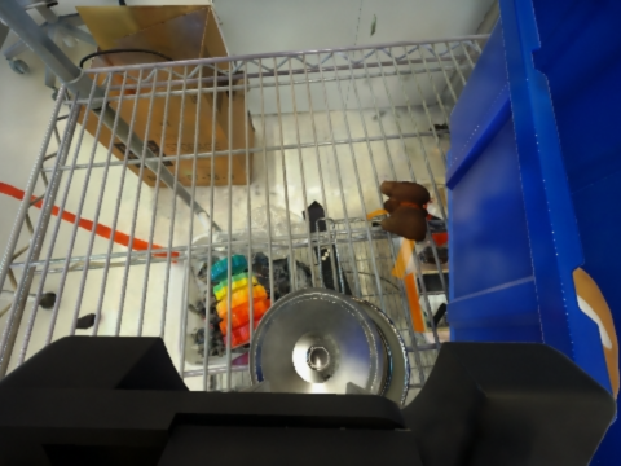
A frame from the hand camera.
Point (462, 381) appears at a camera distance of 0.04 m.
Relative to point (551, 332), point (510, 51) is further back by 0.06 m.
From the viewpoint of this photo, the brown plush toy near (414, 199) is 0.25 m away.
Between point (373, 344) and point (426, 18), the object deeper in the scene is point (426, 18).
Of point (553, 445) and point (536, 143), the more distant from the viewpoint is point (536, 143).
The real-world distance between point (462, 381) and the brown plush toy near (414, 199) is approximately 0.23 m.
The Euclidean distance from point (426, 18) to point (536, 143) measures 1.07 m.
